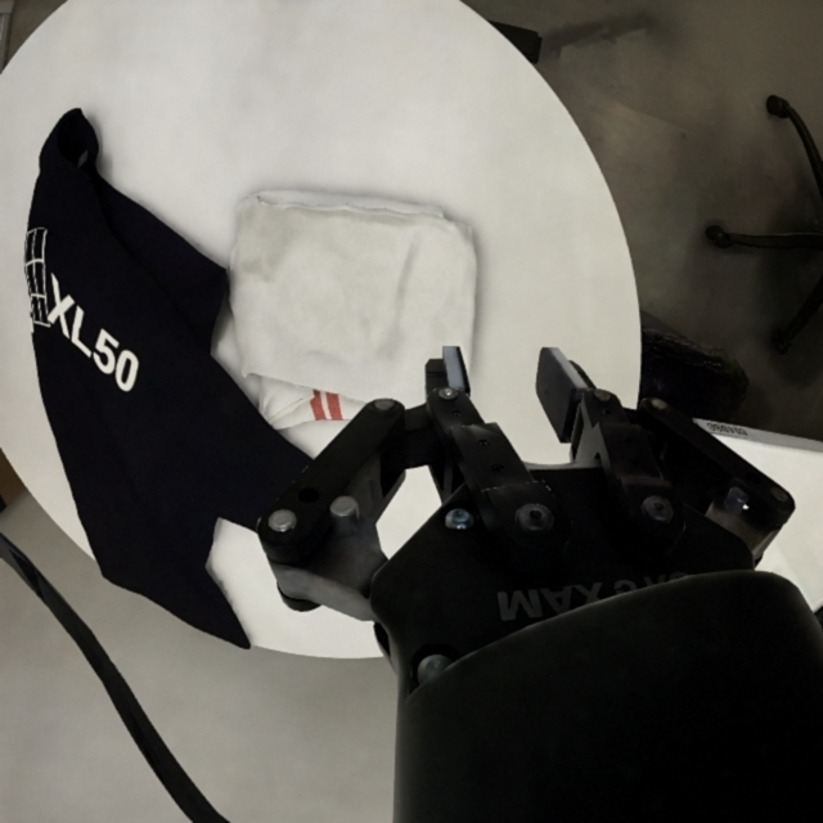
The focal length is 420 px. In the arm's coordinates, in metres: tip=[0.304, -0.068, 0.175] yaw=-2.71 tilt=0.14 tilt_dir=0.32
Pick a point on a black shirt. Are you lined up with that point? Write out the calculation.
Black shirt: at (124, 292)
Going straight down, the gripper lands at: (489, 289)
Offset right in the image ≈ -0.300 m
Offset up in the image ≈ 0.008 m
Image right, in the arm's axes = (cos(yaw), sin(yaw)) = (cos(-2.71), sin(-2.71)) = (-0.908, -0.418)
Image up, in the arm's axes = (-sin(yaw), cos(yaw)) = (0.418, -0.908)
Move = offset right * image right + offset up * image up = -0.300 * (-0.908, -0.418) + 0.008 * (0.418, -0.908) = (0.276, 0.118) m
Goal = tip + move = (0.304, -0.068) + (0.276, 0.118) = (0.580, 0.050) m
Distance to move = sqrt(0.276^2 + 0.118^2) = 0.300 m
Lined up (within 0.02 m)? 0.300 >= 0.02, so no
